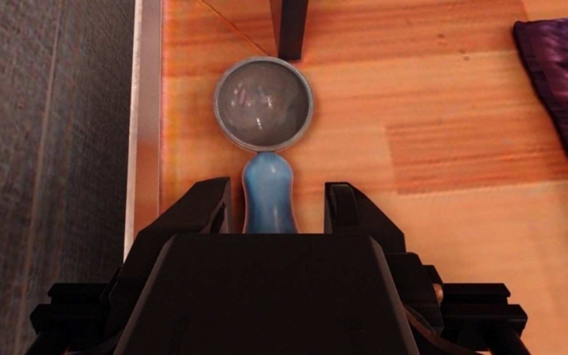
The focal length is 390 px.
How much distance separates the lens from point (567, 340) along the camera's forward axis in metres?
0.131

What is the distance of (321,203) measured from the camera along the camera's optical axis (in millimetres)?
147

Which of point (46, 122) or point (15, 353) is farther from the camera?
point (46, 122)

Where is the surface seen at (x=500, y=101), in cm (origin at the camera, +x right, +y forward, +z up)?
(9.1, 16.1, 3.2)

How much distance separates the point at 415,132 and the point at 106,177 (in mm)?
197

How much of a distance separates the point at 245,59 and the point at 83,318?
101 mm

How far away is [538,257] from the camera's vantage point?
0.140m

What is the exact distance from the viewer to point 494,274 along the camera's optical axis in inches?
5.44

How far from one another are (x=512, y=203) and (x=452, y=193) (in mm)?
23

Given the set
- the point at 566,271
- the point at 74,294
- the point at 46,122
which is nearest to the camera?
the point at 74,294

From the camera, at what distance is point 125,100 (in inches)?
11.91

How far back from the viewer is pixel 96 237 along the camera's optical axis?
9.14 inches

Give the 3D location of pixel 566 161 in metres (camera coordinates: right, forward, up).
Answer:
(0.112, 0.153, 0.006)

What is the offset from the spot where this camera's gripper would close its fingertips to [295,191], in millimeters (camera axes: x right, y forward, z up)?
(7, 26, 7)

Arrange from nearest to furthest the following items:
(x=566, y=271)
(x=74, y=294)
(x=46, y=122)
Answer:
(x=74, y=294), (x=566, y=271), (x=46, y=122)

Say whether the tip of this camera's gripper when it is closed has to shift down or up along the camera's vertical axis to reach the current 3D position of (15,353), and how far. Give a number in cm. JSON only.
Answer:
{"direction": "down", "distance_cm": 5.8}

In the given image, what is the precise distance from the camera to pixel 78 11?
0.236 m

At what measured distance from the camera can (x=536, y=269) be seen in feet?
0.456

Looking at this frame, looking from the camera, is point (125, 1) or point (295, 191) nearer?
point (295, 191)

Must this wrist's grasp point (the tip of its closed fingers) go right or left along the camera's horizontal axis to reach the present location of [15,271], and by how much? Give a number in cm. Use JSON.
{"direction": "left", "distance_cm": 10.8}

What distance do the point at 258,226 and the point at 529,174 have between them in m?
0.109

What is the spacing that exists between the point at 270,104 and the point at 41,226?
12.0 centimetres

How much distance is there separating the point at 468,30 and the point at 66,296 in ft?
0.599

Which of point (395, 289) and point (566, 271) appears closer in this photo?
point (395, 289)

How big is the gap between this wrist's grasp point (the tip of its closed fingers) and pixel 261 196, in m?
0.010

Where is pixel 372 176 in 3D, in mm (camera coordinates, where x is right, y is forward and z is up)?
(35, 150, 0)

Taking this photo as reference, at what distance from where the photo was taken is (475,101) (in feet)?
0.529
